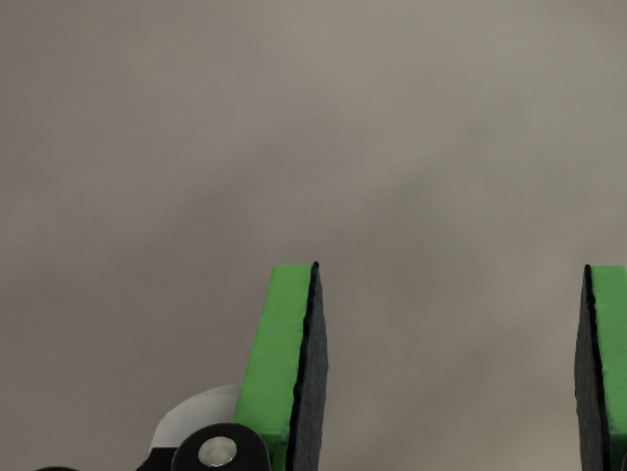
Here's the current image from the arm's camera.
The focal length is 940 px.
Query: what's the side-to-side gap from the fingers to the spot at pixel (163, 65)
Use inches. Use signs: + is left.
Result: 2.6
